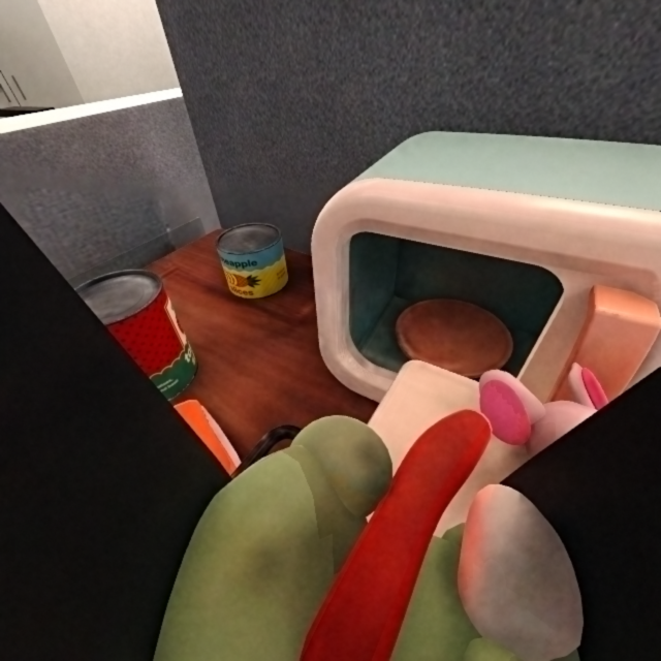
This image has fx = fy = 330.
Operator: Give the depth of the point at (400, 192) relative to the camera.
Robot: Roughly 13.2 centimeters from the viewpoint.
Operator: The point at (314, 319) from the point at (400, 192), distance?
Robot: I get 18.7 centimeters.
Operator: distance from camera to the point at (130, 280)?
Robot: Maybe 23.1 centimeters.
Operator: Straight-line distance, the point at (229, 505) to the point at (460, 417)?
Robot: About 4.5 centimeters, straight-line.
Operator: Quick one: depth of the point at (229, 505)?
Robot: Around 4.2 centimeters.
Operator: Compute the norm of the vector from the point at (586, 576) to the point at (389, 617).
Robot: Approximately 2.3 centimeters.
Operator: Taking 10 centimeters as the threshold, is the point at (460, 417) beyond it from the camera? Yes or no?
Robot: No.
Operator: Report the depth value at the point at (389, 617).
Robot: Somewhere near 3.5 centimeters.
